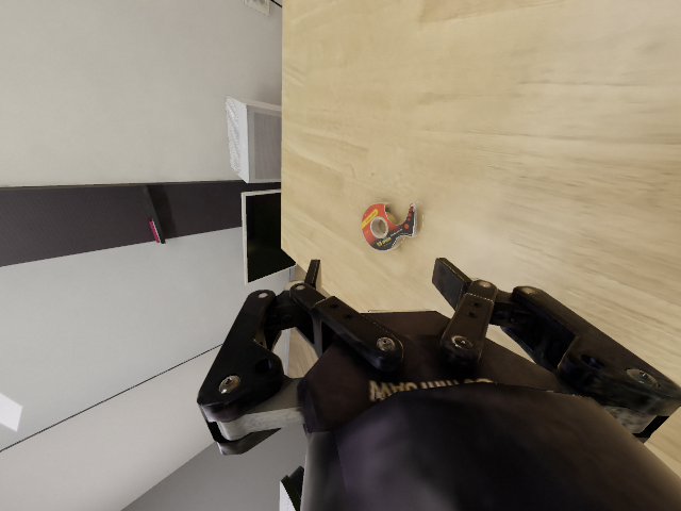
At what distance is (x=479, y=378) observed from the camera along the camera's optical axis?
6.4 cm

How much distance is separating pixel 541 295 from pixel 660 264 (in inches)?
4.47

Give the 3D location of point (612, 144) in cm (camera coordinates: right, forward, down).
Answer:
(17.7, 13.5, -7.3)

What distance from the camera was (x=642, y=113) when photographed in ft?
0.408

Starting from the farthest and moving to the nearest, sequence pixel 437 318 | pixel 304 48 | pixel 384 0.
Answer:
1. pixel 304 48
2. pixel 384 0
3. pixel 437 318

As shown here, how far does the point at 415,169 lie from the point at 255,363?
9.44 inches

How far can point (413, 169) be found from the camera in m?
0.235

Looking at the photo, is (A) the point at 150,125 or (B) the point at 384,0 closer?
(B) the point at 384,0

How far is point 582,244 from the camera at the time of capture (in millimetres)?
156

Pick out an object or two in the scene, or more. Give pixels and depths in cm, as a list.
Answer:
- tape dispenser [376,237]: 28.2 cm

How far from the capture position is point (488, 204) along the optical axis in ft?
0.630

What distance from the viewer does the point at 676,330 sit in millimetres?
135

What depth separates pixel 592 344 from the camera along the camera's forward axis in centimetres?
7.3

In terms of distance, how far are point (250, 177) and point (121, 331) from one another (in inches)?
50.44

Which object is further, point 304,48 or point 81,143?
point 81,143

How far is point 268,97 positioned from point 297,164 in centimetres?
110.6

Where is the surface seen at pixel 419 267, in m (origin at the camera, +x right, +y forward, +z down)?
(0.101, 0.262, 0.016)

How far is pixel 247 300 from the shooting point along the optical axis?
101 mm
